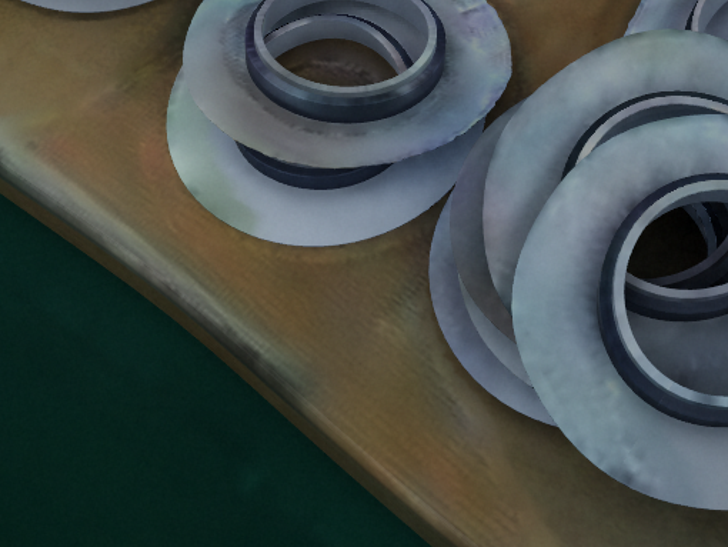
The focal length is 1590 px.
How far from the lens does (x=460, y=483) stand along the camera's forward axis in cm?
48.2

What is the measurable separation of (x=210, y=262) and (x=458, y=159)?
3.56 inches

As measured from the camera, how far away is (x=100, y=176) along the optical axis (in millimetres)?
548

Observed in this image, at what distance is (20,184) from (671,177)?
0.233 meters

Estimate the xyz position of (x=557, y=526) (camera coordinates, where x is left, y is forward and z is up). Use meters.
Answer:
(-0.057, 0.473, -0.075)

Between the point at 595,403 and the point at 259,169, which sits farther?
the point at 259,169

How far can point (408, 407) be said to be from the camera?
49.6 cm

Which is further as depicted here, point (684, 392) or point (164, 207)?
point (164, 207)

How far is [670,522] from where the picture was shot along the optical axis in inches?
18.51

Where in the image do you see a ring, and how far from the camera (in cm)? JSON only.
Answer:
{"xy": [438, 83], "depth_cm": 53.8}

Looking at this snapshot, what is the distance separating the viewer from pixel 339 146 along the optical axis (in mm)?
518

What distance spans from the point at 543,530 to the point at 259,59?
183mm

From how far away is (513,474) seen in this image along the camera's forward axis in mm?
482

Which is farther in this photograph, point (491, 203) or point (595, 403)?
point (491, 203)

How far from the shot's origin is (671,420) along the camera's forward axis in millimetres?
424

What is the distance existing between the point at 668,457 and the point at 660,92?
107 mm

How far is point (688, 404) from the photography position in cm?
41.6

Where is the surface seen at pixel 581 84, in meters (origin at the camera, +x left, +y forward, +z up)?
(-0.064, 0.468, 0.055)
